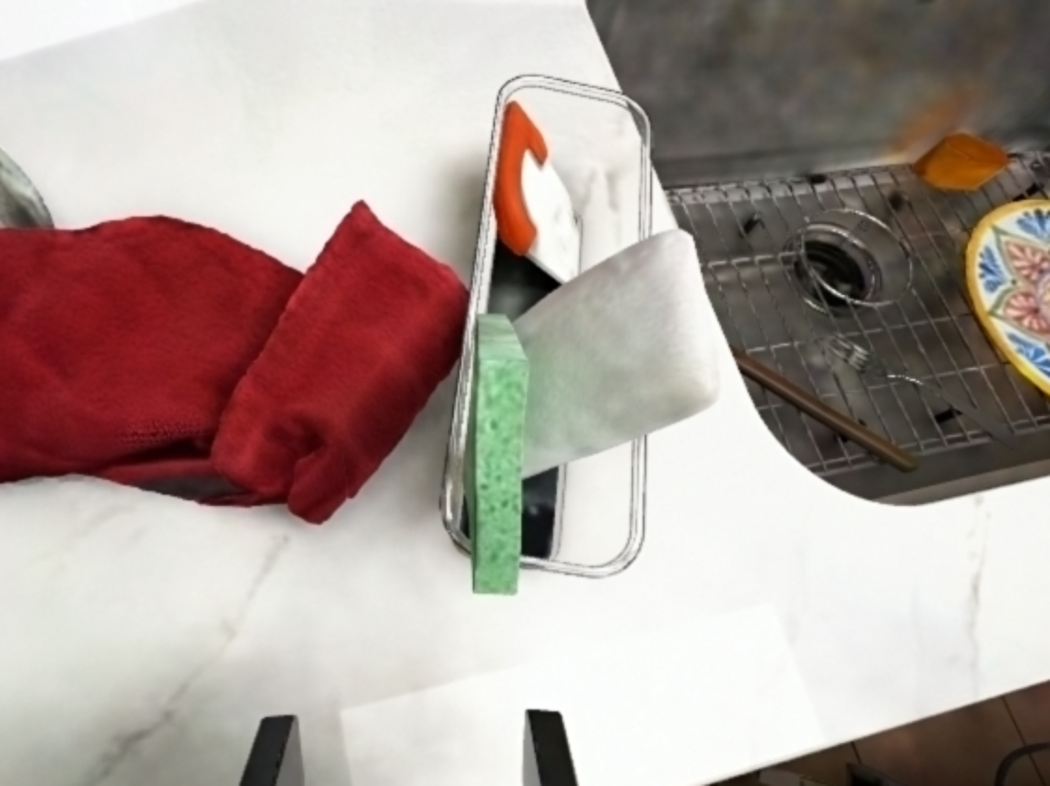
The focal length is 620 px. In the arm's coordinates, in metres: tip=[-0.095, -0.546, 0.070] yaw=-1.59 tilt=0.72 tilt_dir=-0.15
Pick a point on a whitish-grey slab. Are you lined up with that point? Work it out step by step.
Whitish-grey slab: pixel (613, 323)
Going straight down, the gripper lands at: (388, 705)
Error right in the picture ≈ 0.073 m
Error up in the picture ≈ 0.128 m
Picture right, in the arm's axes = (cos(yaw), sin(yaw)) = (cos(-1.59), sin(-1.59)) = (-0.019, -1.000)
Picture up, in the arm's axes = (-sin(yaw), cos(yaw)) = (1.000, -0.019)
Move = error right × picture right + error up × picture up = 0.073 × (-0.019, -1.000) + 0.128 × (1.000, -0.019) = (0.127, -0.075) m
Target = tip + move = (-0.095, -0.546) + (0.127, -0.075) = (0.032, -0.621) m
Length of the move = √(0.127² + (-0.075)²) = 0.147 m
Lined up (within 0.02 m)? 0.147 ≥ 0.02, so no
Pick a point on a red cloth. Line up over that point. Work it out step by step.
Red cloth: pixel (247, 400)
Going straight down, the gripper lands at: (388, 705)
Error right in the picture ≈ -0.057 m
Error up in the picture ≈ 0.108 m
Picture right, in the arm's axes = (cos(yaw), sin(yaw)) = (cos(-1.59), sin(-1.59)) = (-0.019, -1.000)
Picture up, in the arm's axes = (-sin(yaw), cos(yaw)) = (1.000, -0.019)
Move = error right × picture right + error up × picture up = -0.057 × (-0.019, -1.000) + 0.108 × (1.000, -0.019) = (0.109, 0.055) m
Target = tip + move = (-0.095, -0.546) + (0.109, 0.055) = (0.014, -0.491) m
Length of the move = √(0.109² + 0.055²) = 0.122 m
Lined up before the move (within 0.02 m)? 0.122 ≥ 0.02, so no
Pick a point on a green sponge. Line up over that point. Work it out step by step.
Green sponge: pixel (505, 456)
Going straight down, the gripper lands at: (388, 705)
Error right in the picture ≈ 0.026 m
Error up in the picture ≈ 0.069 m
Picture right, in the arm's axes = (cos(yaw), sin(yaw)) = (cos(-1.59), sin(-1.59)) = (-0.019, -1.000)
Picture up, in the arm's axes = (-sin(yaw), cos(yaw)) = (1.000, -0.019)
Move = error right × picture right + error up × picture up = 0.026 × (-0.019, -1.000) + 0.069 × (1.000, -0.019) = (0.069, -0.027) m
Target = tip + move = (-0.095, -0.546) + (0.069, -0.027) = (-0.026, -0.573) m
Length of the move = √(0.069² + (-0.027)²) = 0.074 m
Lined up before the move (within 0.02 m)? 0.074 ≥ 0.02, so no
